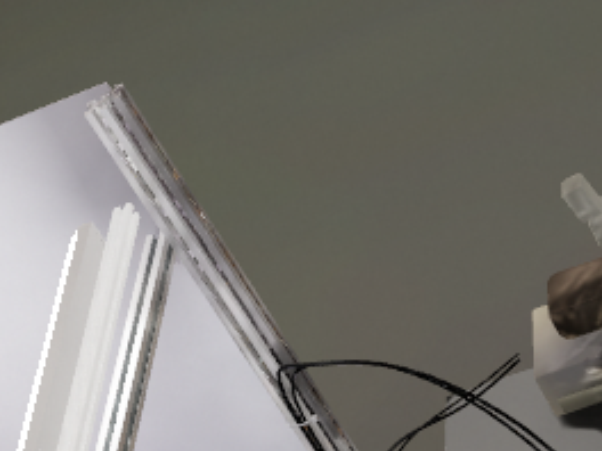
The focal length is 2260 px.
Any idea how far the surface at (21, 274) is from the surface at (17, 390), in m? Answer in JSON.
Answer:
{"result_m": 0.20}
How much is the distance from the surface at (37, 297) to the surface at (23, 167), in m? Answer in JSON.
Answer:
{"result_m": 0.20}
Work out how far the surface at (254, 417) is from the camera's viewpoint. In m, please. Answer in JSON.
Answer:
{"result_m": 2.99}
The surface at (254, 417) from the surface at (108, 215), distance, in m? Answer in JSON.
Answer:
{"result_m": 0.37}
